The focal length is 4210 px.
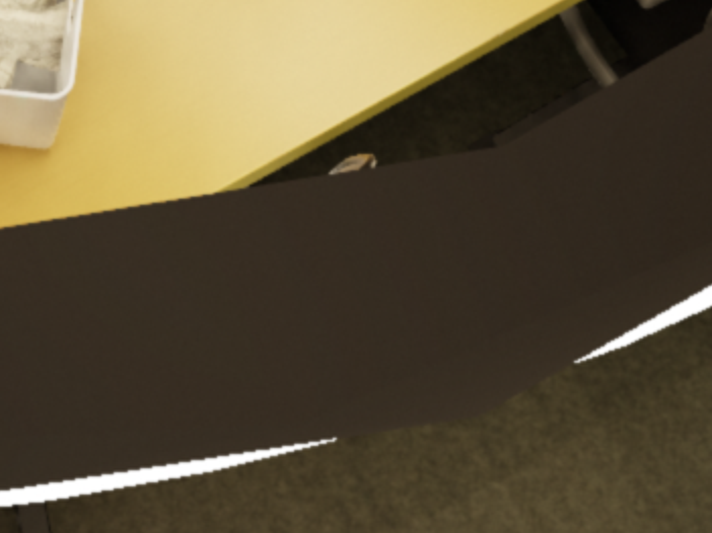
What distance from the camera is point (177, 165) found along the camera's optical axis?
4388 mm

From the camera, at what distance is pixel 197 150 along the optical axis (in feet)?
14.427

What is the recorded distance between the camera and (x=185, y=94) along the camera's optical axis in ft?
14.517

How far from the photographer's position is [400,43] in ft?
14.696

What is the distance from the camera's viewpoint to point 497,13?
450.9 cm

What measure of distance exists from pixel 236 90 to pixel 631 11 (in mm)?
679

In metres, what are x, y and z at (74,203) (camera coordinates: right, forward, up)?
(-0.291, 4.355, 0.065)

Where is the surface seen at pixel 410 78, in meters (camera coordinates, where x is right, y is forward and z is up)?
(0.058, 4.463, 0.200)

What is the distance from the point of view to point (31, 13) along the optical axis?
4352 millimetres

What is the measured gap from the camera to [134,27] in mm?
4453

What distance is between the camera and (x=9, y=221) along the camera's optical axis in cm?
433.8

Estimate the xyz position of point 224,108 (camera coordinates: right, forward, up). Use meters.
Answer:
(-0.138, 4.422, 0.166)

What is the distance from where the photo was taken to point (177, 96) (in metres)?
4.423
